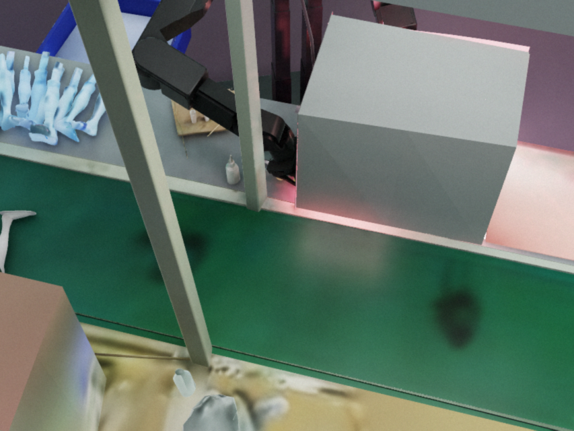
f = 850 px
Distance of the light grey box at x=361, y=152 from the lens? -> 5.9 feet
Report the depth value at the spot at x=398, y=280. -> 6.4 feet
Say which is more distant from the camera: the spot at x=284, y=85 or the spot at x=383, y=217. -> the spot at x=284, y=85
Which is closer: the spot at x=200, y=110, the spot at x=125, y=76? -> the spot at x=125, y=76
